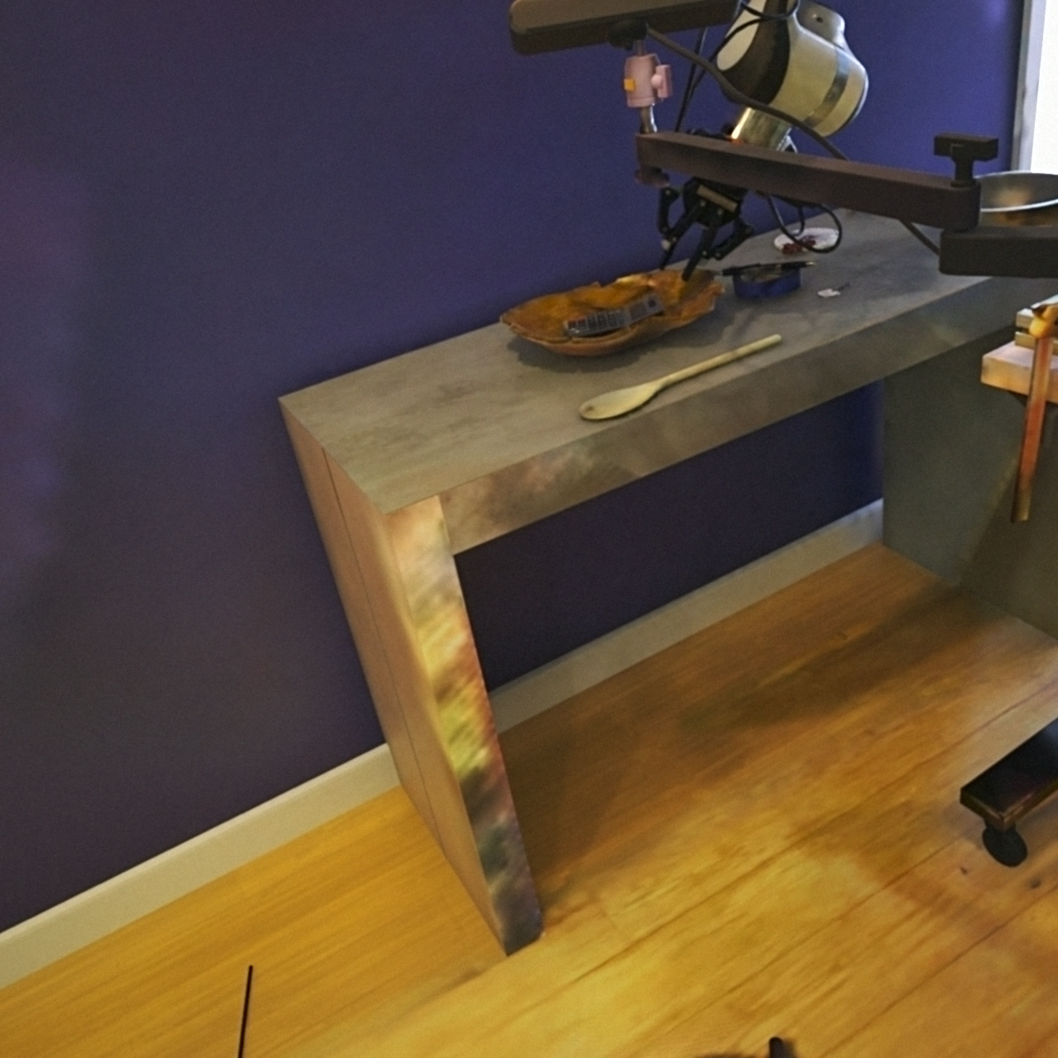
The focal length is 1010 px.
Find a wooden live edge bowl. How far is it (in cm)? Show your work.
Location: (587, 301)
Opposite edges: (524, 338), (726, 285)
Apparent span = √((726 - 524)² + (338 - 285)²) = 209 px
Real span ≈ 28.5 cm
Distance = focal length × real span / apparent span = 1010 × 28.5 / 209 = 137.7 cm
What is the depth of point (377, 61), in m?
1.327
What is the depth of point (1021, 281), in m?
1.411
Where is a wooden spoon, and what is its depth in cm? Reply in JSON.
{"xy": [640, 393], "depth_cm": 122.6}
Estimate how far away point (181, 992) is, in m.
1.510
